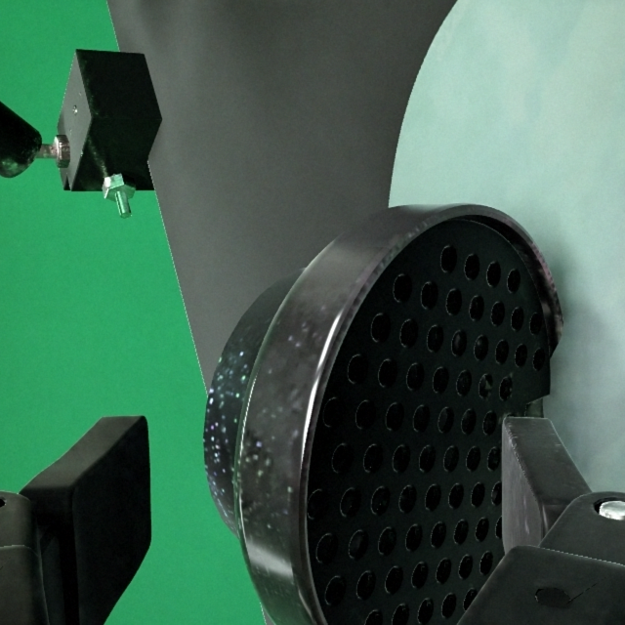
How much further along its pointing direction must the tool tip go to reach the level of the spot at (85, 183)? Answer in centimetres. Roughly 36 centimetres.
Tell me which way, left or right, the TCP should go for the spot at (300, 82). Left for the spot at (300, 82).
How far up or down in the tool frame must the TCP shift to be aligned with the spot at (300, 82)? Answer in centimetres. Move 8 centimetres up.
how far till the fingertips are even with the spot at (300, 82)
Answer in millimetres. 207 millimetres along the approach axis.
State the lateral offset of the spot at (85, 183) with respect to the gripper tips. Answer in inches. 6 inches left or so.
